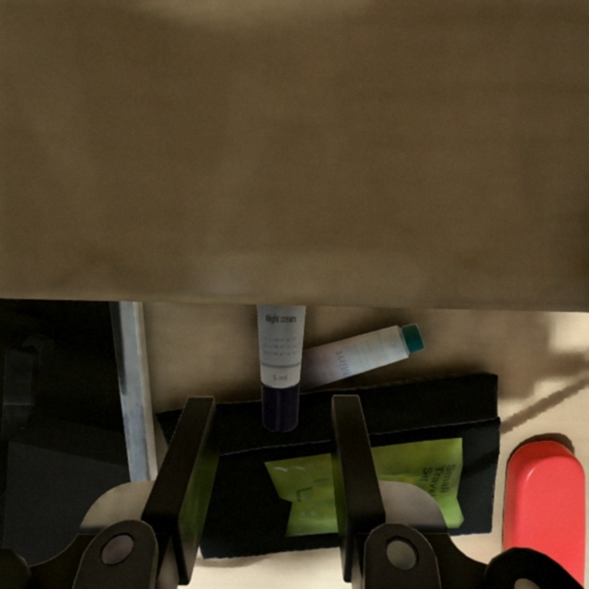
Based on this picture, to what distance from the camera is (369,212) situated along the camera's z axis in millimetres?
79

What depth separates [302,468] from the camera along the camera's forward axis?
189 millimetres

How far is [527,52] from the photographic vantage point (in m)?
0.07

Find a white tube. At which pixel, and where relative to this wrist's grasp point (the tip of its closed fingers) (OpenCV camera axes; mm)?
(375, 346), offset (42, -14, 59)

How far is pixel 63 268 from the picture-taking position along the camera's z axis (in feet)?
0.27

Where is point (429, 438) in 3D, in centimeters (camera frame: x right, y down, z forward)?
(6.8, 7.3, 18.8)

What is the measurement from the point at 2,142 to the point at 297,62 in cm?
6.0

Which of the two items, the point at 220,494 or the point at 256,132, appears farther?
the point at 220,494

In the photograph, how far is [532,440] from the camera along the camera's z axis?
20.4cm

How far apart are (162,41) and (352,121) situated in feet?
0.12

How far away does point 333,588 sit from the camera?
242mm

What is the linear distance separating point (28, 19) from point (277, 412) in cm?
14.7

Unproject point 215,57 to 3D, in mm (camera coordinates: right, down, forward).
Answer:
(-15, -44, 69)

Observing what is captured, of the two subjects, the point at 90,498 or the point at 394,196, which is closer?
the point at 394,196

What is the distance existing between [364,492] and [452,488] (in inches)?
5.98

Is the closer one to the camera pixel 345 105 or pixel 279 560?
pixel 345 105

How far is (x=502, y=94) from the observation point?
0.234 ft

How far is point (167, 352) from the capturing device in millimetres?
184
